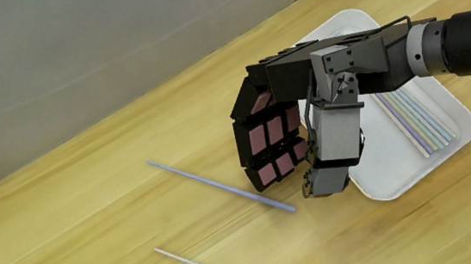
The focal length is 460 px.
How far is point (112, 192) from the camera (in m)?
0.74
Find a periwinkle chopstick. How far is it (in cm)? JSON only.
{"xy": [216, 184], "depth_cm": 71.5}
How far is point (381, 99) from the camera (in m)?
0.73
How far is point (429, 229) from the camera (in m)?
0.66
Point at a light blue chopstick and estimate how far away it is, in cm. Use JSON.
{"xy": [447, 137], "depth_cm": 69.3}
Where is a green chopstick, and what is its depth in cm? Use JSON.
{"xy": [439, 144], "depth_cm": 69.1}
